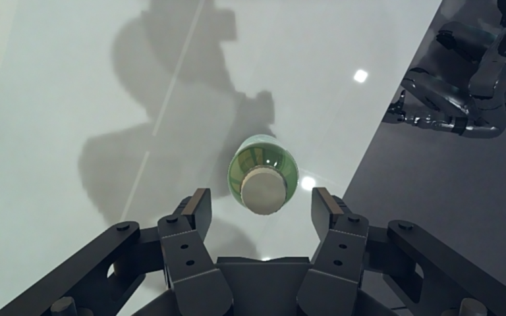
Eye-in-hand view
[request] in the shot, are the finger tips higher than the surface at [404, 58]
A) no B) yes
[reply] A
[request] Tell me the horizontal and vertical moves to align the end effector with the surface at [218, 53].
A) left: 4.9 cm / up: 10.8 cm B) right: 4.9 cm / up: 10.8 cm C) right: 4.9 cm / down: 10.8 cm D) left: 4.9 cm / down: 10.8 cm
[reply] A
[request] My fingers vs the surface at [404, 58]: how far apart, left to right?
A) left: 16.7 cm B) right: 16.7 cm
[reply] B
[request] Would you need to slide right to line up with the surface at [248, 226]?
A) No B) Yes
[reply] A
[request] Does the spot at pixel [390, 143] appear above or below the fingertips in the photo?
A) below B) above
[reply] B
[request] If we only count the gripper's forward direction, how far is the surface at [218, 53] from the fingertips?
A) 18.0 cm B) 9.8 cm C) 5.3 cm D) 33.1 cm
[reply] A
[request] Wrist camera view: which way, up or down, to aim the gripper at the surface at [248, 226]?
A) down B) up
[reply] A
